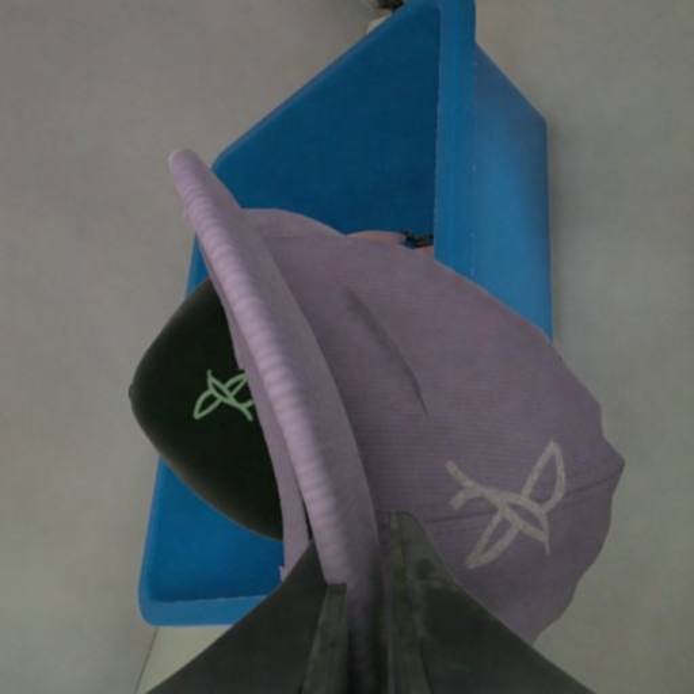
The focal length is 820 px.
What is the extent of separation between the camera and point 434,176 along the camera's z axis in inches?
26.65

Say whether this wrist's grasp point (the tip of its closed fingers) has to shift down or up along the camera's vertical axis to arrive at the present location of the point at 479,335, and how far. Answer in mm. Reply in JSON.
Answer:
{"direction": "up", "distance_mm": 30}

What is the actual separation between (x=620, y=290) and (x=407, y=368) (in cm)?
34.9

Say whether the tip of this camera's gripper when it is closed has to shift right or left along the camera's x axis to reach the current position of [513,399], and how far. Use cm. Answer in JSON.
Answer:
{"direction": "right", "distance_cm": 3.5}

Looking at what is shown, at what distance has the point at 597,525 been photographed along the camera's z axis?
0.670 ft

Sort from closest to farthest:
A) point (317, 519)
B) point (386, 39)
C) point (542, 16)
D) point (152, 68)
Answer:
point (317, 519)
point (386, 39)
point (542, 16)
point (152, 68)

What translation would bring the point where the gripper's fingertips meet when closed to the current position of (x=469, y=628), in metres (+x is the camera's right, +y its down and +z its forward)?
(0.010, 0.004, -0.050)

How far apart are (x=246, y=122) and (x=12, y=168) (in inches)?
9.18

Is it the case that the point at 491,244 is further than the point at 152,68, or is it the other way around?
the point at 152,68

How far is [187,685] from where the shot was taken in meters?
0.077

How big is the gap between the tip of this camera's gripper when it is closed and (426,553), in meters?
0.024

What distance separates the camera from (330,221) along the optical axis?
76.0cm

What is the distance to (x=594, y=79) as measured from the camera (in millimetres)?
574

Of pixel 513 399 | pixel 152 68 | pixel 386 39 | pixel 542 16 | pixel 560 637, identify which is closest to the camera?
pixel 513 399

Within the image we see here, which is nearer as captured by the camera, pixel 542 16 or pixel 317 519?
pixel 317 519

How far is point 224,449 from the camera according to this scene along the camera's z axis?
49.5cm

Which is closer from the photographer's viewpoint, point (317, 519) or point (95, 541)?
point (317, 519)

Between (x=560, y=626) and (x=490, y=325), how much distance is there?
1.032 feet

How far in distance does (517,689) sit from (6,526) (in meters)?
0.764

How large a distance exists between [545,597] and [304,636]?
12.8 cm

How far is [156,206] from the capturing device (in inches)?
31.19

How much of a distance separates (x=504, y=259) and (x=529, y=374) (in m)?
0.311

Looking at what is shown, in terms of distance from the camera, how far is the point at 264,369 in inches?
4.08

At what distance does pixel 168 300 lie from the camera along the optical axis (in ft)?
2.662

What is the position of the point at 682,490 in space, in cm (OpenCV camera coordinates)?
(17.6, 7.5, 43.3)

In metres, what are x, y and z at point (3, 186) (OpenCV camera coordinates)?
(-0.297, -0.139, 0.713)

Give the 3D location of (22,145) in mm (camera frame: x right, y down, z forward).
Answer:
(-283, -175, 718)
